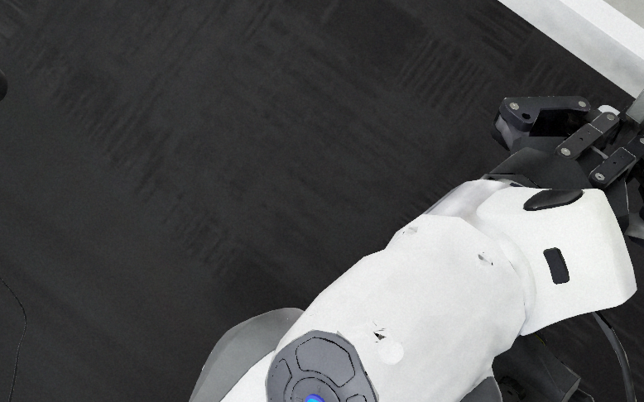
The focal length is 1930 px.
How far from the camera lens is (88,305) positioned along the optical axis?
2.677m

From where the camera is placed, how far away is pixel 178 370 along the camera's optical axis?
8.672 ft

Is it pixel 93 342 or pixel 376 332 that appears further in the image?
pixel 93 342

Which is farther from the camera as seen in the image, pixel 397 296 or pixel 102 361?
pixel 102 361

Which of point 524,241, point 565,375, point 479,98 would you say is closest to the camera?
point 524,241

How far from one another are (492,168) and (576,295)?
1.582 m

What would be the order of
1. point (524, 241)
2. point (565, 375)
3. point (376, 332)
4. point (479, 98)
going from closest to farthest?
point (376, 332) → point (524, 241) → point (565, 375) → point (479, 98)

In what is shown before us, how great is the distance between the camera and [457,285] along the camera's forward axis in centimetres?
99.4

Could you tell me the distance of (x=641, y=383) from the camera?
253.3cm

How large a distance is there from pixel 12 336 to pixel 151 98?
380 millimetres

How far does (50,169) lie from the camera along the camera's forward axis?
2.713 meters

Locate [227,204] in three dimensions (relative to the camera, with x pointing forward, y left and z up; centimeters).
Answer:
(266.2, 13.0, -0.5)

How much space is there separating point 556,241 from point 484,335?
64 millimetres

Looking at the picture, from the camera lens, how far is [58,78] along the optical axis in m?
2.728

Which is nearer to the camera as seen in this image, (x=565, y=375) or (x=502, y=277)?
(x=502, y=277)

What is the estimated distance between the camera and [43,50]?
273.7cm

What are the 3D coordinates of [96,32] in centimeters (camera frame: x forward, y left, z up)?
(272.7, 31.7, 23.7)

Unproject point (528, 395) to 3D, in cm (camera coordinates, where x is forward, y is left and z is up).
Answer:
(112.3, -12.0, -11.4)

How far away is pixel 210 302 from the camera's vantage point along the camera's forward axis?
8.687ft

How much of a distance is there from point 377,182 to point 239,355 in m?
1.566

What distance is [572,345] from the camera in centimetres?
255.5

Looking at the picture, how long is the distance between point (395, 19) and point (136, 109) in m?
0.381

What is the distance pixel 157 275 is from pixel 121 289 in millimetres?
55
